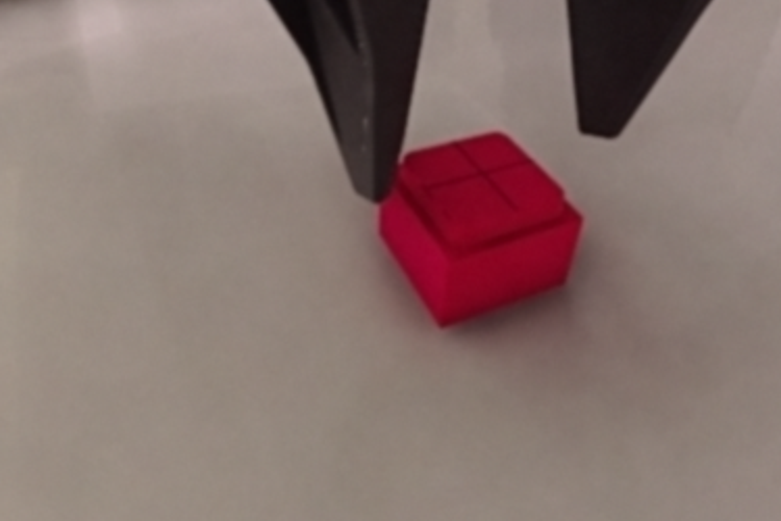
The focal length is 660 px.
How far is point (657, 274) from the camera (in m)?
0.139
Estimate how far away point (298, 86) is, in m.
0.211
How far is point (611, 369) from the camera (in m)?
0.119
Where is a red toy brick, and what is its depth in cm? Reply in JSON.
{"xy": [488, 224], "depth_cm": 12.0}
